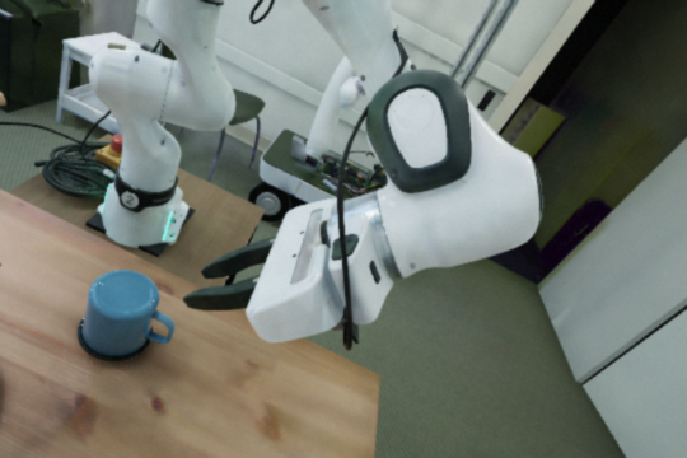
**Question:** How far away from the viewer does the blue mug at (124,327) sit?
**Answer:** About 0.49 m.

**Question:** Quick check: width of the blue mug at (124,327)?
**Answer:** About 0.11 m.

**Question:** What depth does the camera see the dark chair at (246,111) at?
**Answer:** About 2.16 m.

